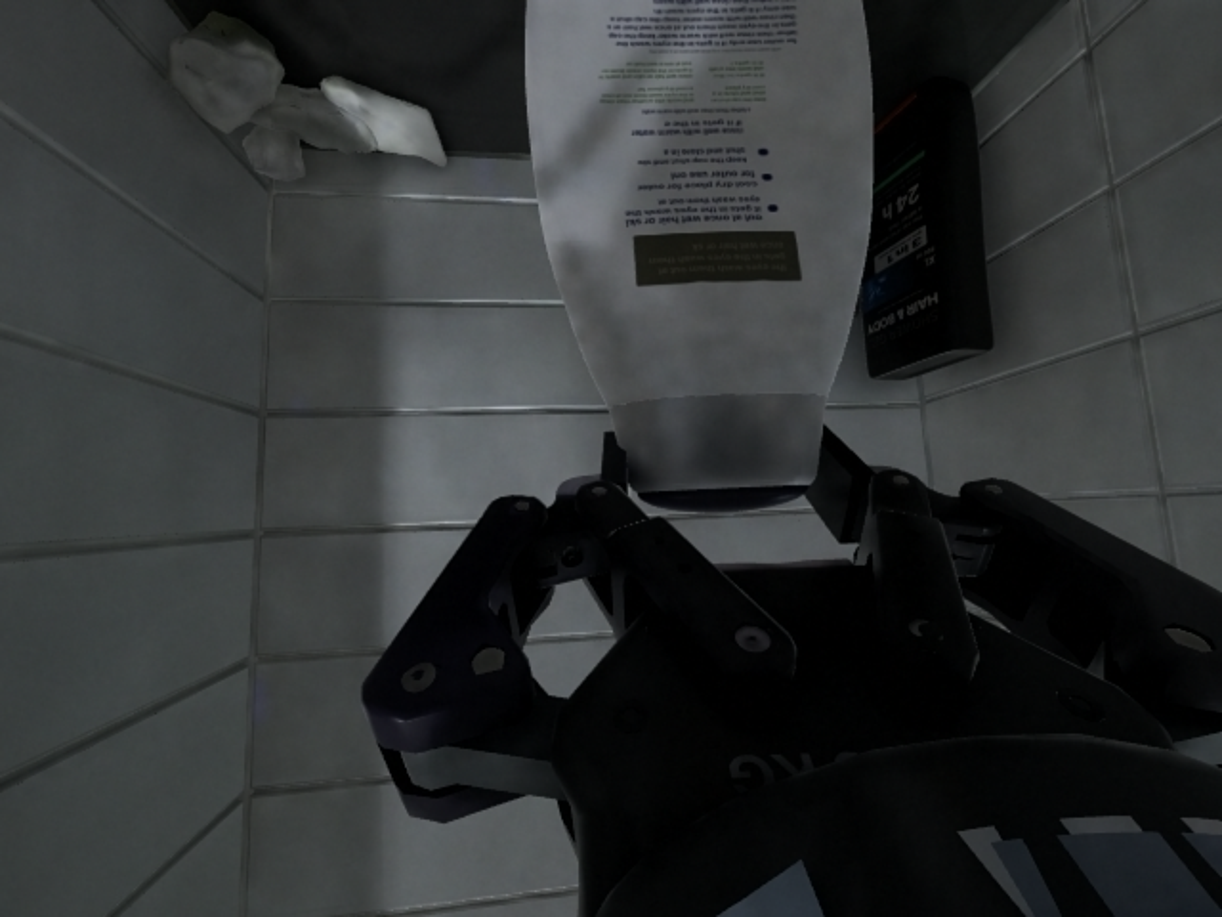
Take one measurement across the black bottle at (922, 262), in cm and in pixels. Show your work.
Actual span ≈ 14.9 cm
Opposite edges: (912, 126), (931, 372)
Apparent span = √((931 − 912)² + (372 − 126)²) = 247 px
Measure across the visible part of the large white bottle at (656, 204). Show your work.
Actual span ≈ 10.0 cm
Opposite edges: (538, 204), (872, 204)
Apparent span = 872 − 538 = 334 px
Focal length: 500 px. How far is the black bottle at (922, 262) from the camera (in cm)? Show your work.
Depth = focal length × actual span ÷ apparent span = 500 × 14.9 ÷ 247 = 30.2 cm
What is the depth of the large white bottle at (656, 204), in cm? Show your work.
Depth = focal length × actual span ÷ apparent span = 500 × 10.0 ÷ 334 = 15.0 cm
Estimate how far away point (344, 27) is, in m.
0.25
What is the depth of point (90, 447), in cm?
19.6
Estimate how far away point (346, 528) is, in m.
0.31
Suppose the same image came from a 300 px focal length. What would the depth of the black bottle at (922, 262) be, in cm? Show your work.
Depth = focal length × actual span ÷ apparent span = 300 × 14.9 ÷ 247 = 18.1 cm
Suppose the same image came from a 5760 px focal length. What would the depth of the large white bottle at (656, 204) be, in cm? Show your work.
Depth = focal length × actual span ÷ apparent span = 5760 × 10.0 ÷ 334 = 172.5 cm
